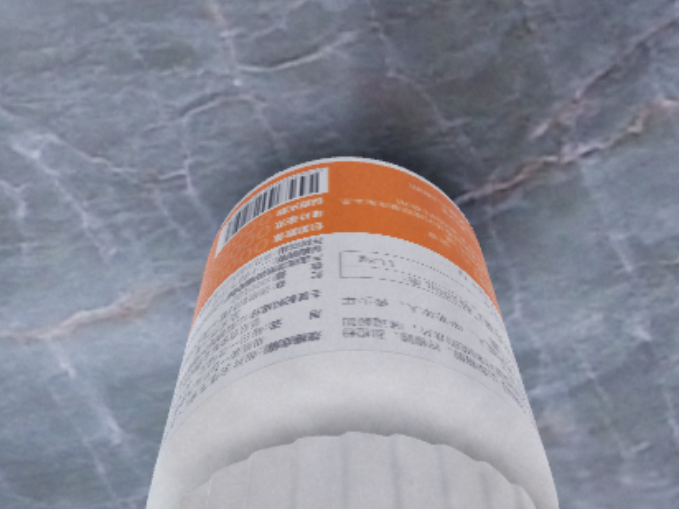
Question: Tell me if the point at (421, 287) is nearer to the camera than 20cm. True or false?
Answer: True

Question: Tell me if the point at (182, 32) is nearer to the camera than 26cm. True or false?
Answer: True

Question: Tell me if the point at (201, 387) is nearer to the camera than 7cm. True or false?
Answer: False

